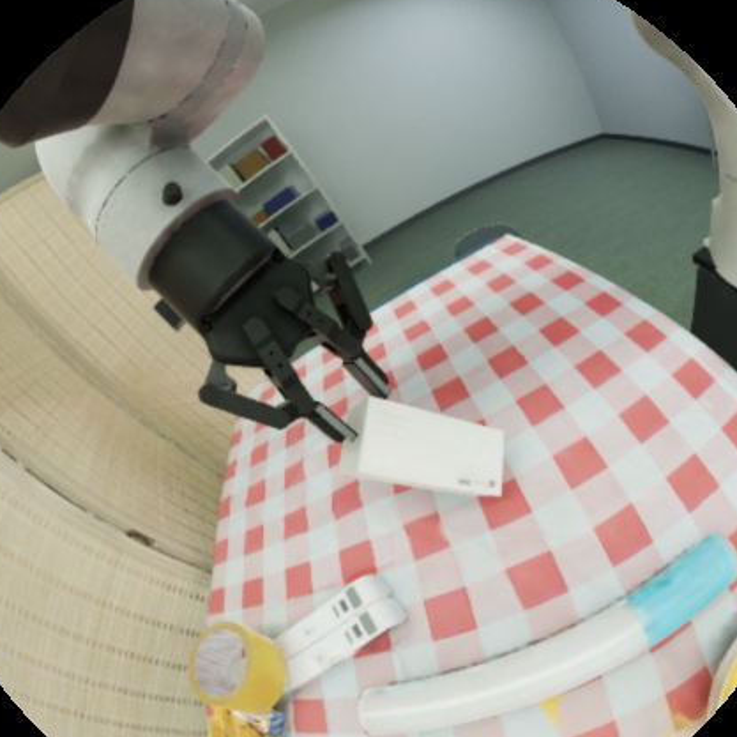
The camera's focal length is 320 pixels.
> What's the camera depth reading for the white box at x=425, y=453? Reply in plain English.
From the viewpoint of this photo, the white box at x=425, y=453 is 0.222 m away.
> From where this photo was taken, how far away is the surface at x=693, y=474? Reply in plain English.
Seen from the camera, the surface at x=693, y=474 lies at a depth of 0.160 m.
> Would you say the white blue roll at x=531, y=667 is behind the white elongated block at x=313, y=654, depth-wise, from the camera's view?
Nope.
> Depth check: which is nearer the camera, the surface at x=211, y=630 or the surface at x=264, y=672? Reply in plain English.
In the comparison between the surface at x=211, y=630 and the surface at x=264, y=672, the closer to the camera is the surface at x=264, y=672.
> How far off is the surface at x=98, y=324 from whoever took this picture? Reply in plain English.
The distance between the lens and the surface at x=98, y=324 is 0.662 m.
